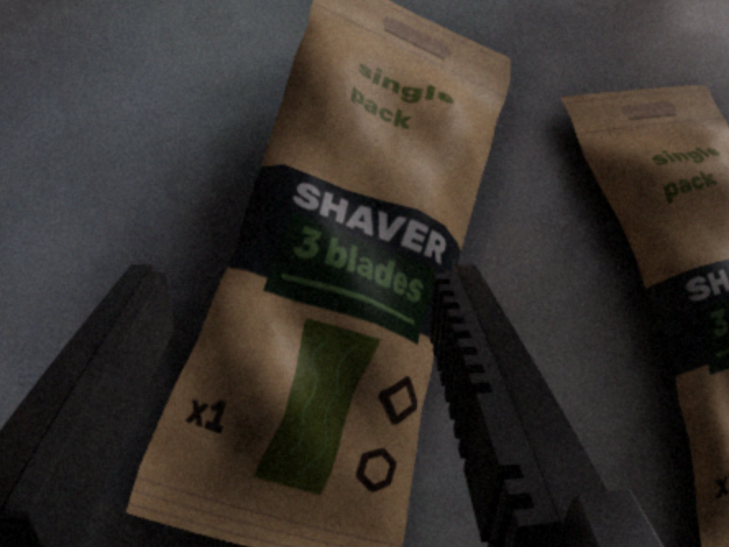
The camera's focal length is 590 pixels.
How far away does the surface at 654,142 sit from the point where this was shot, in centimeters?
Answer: 16.8 cm
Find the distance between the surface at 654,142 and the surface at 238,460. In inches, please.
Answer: 5.9 in
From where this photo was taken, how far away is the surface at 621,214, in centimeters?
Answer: 16.3 cm
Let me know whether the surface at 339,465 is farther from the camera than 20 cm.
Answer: No
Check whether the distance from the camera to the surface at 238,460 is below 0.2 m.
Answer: Yes
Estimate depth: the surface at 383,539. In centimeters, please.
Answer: 13.4 cm
